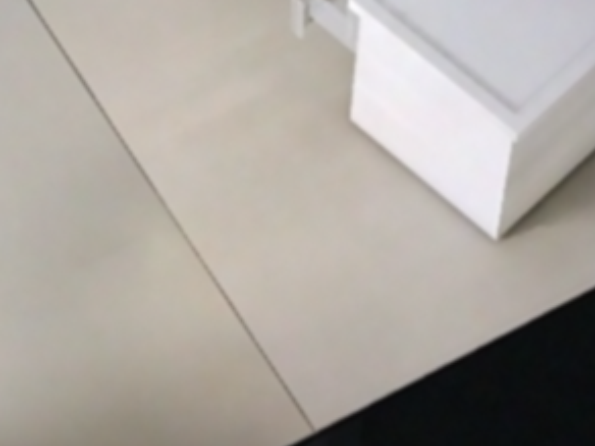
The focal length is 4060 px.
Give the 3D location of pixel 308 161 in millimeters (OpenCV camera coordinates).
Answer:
(13, -69, 4569)

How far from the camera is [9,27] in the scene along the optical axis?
4.64m

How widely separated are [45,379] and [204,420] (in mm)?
180

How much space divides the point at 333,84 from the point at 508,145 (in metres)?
0.34

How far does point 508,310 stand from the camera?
448.5 centimetres

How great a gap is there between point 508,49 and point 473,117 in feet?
0.27

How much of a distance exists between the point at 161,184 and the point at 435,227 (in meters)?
0.31

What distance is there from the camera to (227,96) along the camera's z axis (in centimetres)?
460.7

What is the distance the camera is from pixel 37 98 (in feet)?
15.08

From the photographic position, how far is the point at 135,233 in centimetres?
451.6

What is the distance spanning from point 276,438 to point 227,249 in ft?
0.79

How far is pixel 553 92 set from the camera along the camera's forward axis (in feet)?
14.27

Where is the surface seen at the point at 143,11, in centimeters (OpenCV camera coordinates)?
(-17.7, -24.3, 465.9)

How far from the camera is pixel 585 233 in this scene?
4536mm

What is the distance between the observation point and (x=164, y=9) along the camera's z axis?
183.53 inches

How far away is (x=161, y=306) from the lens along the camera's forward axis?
4.47 m

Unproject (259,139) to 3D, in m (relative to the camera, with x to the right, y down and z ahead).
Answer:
(-0.043, -0.094, 4.581)
